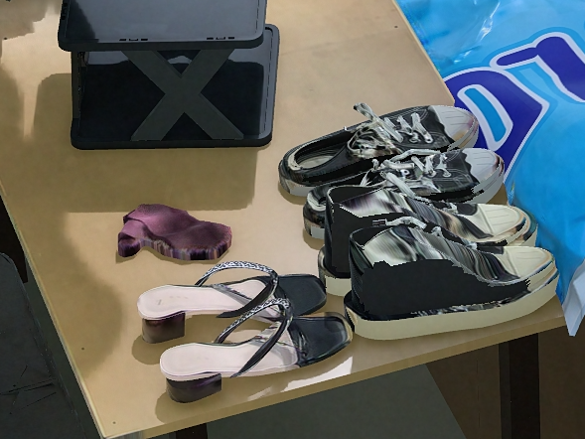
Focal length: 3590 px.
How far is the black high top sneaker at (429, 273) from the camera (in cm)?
460.6
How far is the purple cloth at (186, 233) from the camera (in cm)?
456.9
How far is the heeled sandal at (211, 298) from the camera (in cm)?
461.0
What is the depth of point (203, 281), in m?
4.45
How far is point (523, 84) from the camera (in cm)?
474.5
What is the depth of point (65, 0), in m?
4.67
